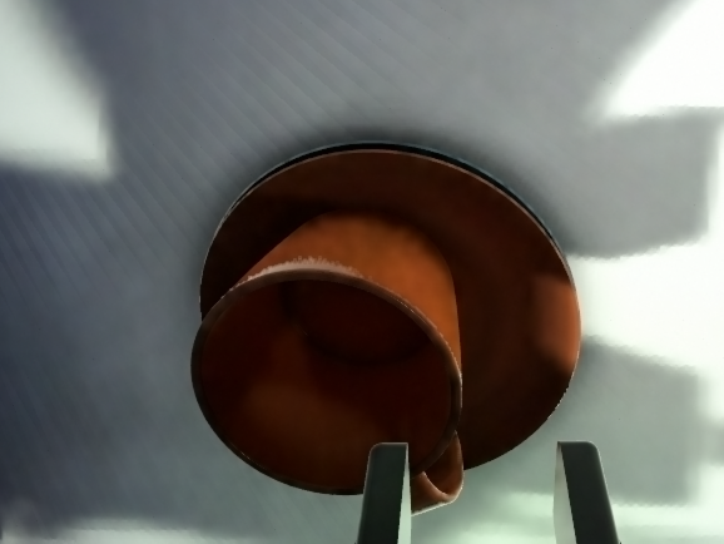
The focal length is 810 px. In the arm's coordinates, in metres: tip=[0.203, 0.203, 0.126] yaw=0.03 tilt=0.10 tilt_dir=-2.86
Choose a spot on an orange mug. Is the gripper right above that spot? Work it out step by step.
Orange mug: at (336, 287)
Where the gripper would land: (503, 283)
Gap right in the picture ~ -0.042 m
Gap up in the picture ~ -0.002 m
Picture right, in the arm's axes = (cos(yaw), sin(yaw)) = (cos(0.03), sin(0.03)) = (1.000, 0.030)
Picture up, in the arm's axes = (-sin(yaw), cos(yaw)) = (-0.030, 1.000)
Move = gap right * picture right + gap up * picture up = -0.042 * (1.000, 0.030) + (-0.002) * (-0.030, 1.000) = (-0.042, -0.003) m
Goal = tip + move = (0.203, 0.203) + (-0.042, -0.003) = (0.161, 0.200) m
Length of the move = sqrt((-0.042)**2 + (-0.003)**2) = 0.042 m
Lined up (within 0.02 m)? 0.042 >= 0.02, so no
